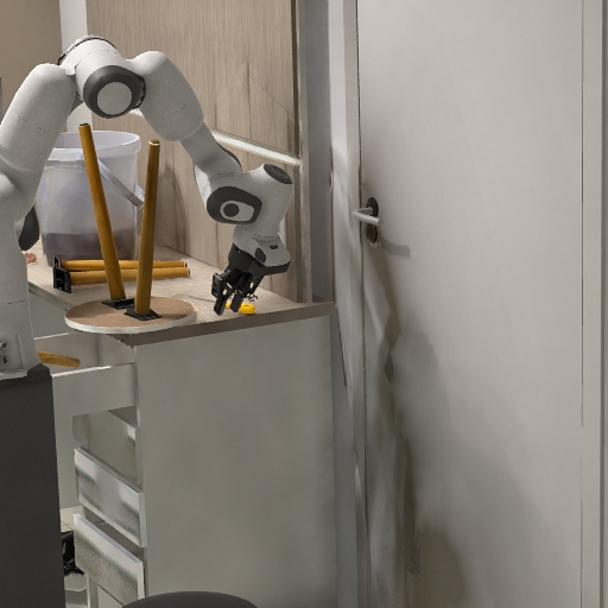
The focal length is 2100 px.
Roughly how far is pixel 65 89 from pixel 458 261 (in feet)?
2.777

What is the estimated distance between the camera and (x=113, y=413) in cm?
462.4

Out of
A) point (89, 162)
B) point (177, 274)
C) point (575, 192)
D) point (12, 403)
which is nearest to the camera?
point (575, 192)

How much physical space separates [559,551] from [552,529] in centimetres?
4.5

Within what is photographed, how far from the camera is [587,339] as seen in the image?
3813 millimetres

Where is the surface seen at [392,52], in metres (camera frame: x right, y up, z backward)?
(0.181, 0.513, -4.290)

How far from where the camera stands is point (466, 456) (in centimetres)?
425.3

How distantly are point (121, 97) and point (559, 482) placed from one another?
109.9cm

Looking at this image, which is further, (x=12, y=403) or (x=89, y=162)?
(x=89, y=162)

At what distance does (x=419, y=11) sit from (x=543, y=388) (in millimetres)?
801

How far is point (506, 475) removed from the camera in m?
4.126

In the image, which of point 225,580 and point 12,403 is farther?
point 225,580

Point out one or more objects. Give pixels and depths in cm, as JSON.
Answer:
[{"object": "drawer", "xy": [106, 494], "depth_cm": 472.7}, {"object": "yellow brown wooden leg", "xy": [145, 266], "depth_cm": 448.0}, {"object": "partly assembled round table", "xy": [108, 311], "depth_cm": 459.1}]

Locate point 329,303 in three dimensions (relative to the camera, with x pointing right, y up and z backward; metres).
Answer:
(0.057, 0.001, -4.663)

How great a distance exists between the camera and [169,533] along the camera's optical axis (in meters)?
4.610

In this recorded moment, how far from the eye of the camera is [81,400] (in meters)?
4.468

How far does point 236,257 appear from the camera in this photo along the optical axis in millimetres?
4331

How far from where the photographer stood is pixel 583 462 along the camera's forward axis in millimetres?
3878
